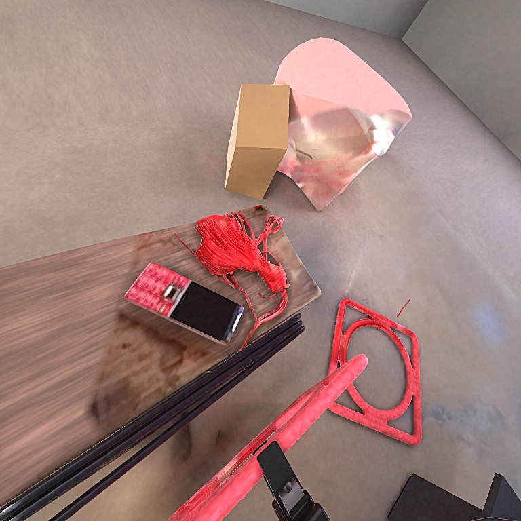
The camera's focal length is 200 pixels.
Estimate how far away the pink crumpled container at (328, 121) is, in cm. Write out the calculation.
Real size ≈ 39.5 cm
Edges: (277, 72), (369, 162)
Apparent size = sqrt((369 - 277)^2 + (162 - 72)^2) = 129 px
Distance = focal length * real size / apparent size = 200 * 39.5 / 129 = 61.2 cm
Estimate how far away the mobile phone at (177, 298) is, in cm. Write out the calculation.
Real size ≈ 12.0 cm
Edges: (136, 279), (236, 326)
Apparent size = sqrt((236 - 136)^2 + (326 - 279)^2) = 110 px
Distance = focal length * real size / apparent size = 200 * 12.0 / 110 = 21.8 cm
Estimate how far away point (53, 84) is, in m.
0.660
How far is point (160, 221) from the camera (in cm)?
59.6
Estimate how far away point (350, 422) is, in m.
0.547
